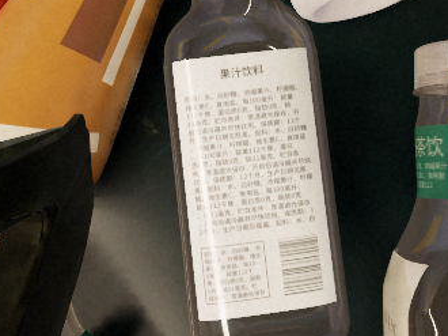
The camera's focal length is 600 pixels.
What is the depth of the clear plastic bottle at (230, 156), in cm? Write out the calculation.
True size ≈ 5.2 cm
Opposite edges: (173, 162), (328, 146)
Size in the image = √((328 − 173)² + (162 − 146)²) = 156 px
Distance = focal length × true size / size in the image = 600 × 5.2 / 156 = 20.0 cm
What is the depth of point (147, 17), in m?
0.224
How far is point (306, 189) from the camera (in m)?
0.197
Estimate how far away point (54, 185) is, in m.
0.080
